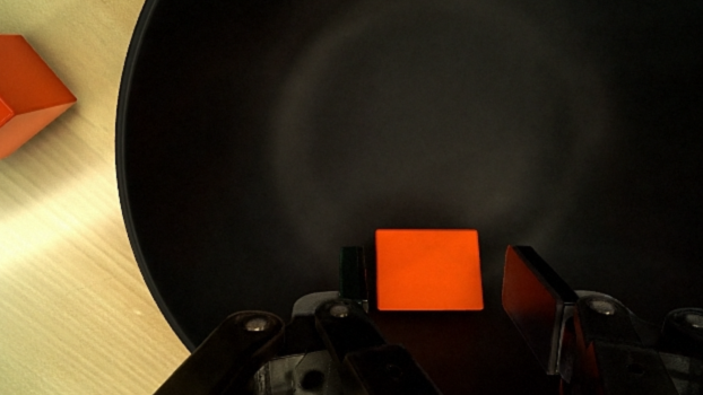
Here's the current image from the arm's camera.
further back: pixel <365, 286> or the orange block at <400, 262>: the orange block at <400, 262>
distance camera to pixel <421, 18>: 17cm
closer to camera (pixel <439, 138> vs pixel <306, 297>): pixel <306, 297>
line length pixel <421, 18> to the orange block at <400, 262>: 8cm
pixel <35, 167> ↔ pixel <348, 68> distance: 12cm
